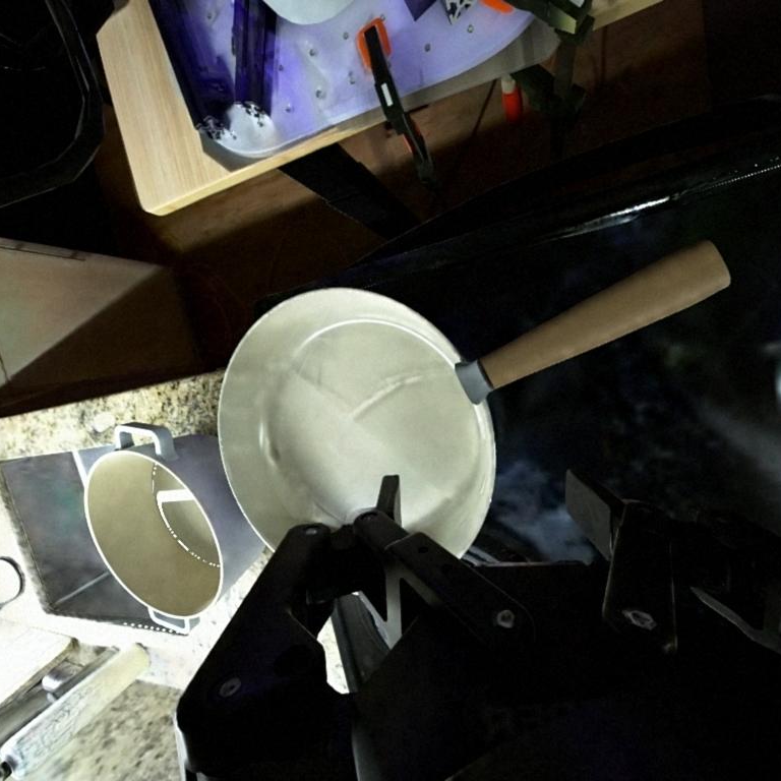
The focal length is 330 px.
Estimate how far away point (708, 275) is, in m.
0.19
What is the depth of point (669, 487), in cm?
27.6
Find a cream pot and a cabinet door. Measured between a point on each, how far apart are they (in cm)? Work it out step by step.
Cream pot: pixel (154, 514), depth ≈ 53.5 cm
Cabinet door: pixel (77, 296), depth ≈ 112.9 cm
Difference across the image ≈ 91.7 cm
Depth difference = 112.9 − 53.5 = 59.4 cm
Total distance = √(difference across the image² + depth difference²) = √(91.7² + 59.4²) = 109.3 cm
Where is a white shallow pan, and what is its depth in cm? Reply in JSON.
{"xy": [294, 379], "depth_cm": 36.6}
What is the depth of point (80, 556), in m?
0.88
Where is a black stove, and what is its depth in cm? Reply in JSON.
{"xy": [674, 136], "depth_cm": 29.1}
